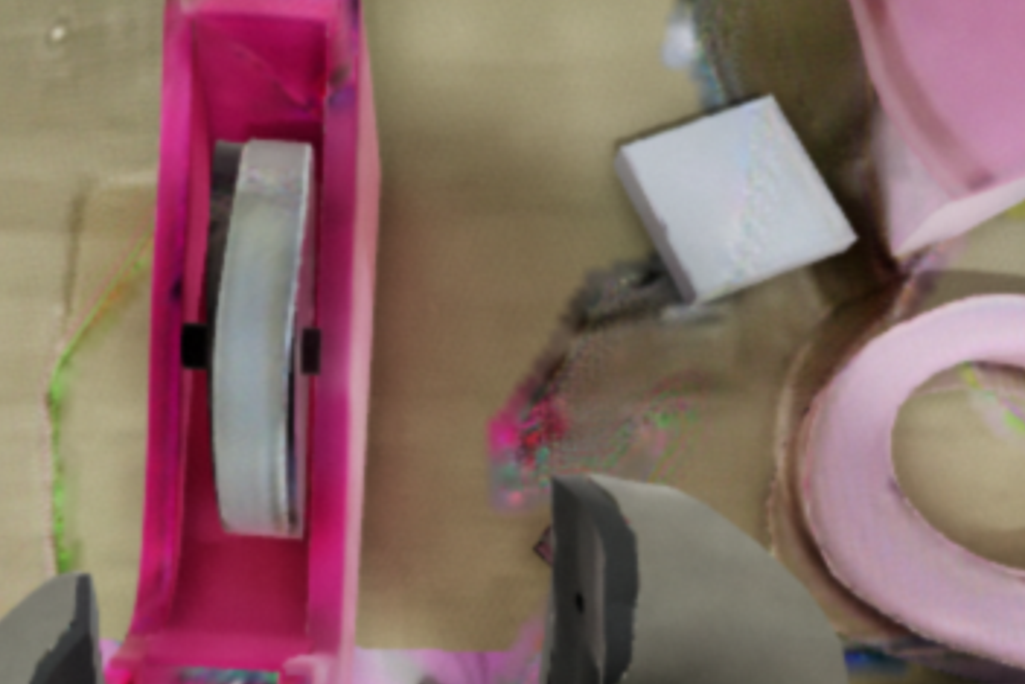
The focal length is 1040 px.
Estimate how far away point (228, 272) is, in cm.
18.9
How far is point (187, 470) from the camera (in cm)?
27.2
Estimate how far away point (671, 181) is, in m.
0.295
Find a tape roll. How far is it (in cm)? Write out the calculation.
Location: (254, 251)
Endpoints: (236, 532), (266, 139)
Apparent span = sqrt((266 - 236)^2 + (532 - 139)^2) = 394 px
True span: about 7.8 cm
Distance from the camera = focal length * true span / apparent span = 1040 * 7.8 / 394 = 20.6 cm
